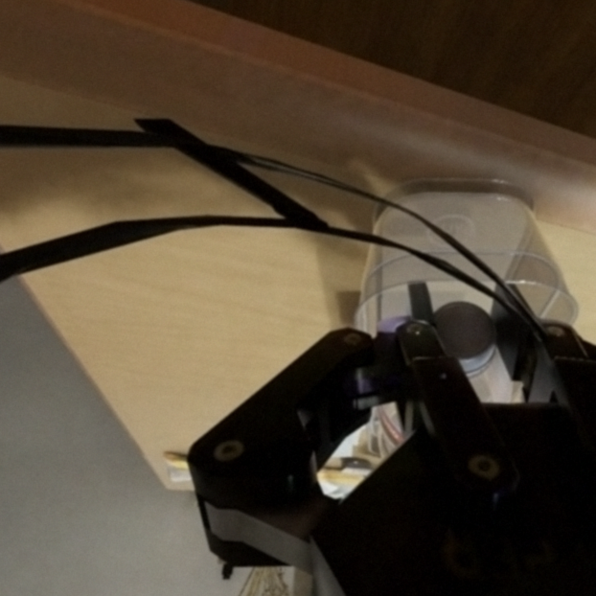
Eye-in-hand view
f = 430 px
How far does point (158, 0) lie from the point of view of this shot? Roughly is fine.
16 cm

dist point (468, 586) to point (499, 41)? Roughly is fine.
100 cm

Camera-to-point (499, 41) range? Roughly is fine.
80 cm

How far back from the lens is point (355, 348)? Roughly is fine.
11 cm

What depth does the camera see point (468, 586) at? Roughly is fine.
6 cm

